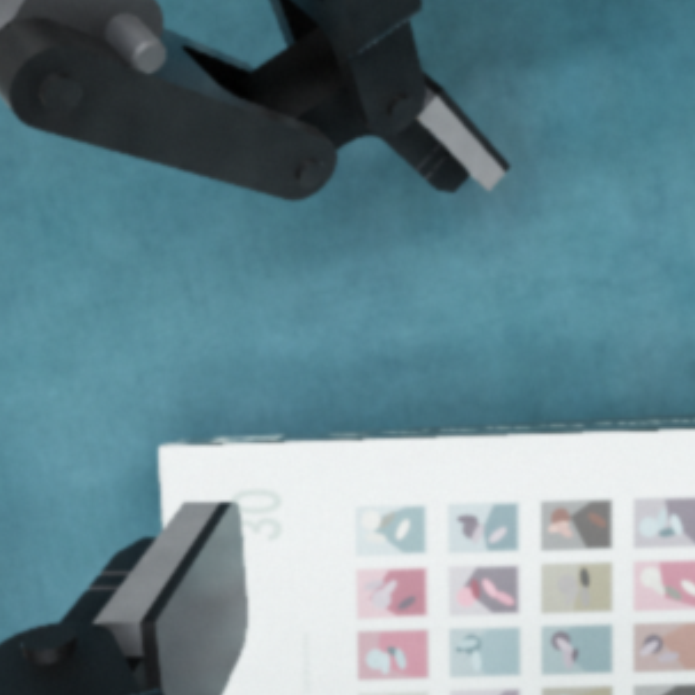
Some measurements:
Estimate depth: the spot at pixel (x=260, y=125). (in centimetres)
Approx. 17 centimeters
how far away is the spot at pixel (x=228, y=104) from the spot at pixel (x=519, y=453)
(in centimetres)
Approx. 10 centimeters
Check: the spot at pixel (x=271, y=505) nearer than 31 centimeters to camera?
Yes
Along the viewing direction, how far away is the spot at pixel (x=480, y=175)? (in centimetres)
Approx. 21 centimeters
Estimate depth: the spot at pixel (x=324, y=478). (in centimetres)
Approx. 23 centimeters
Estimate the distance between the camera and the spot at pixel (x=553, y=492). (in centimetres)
Approx. 22 centimeters
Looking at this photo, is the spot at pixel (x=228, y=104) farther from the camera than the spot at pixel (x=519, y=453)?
No
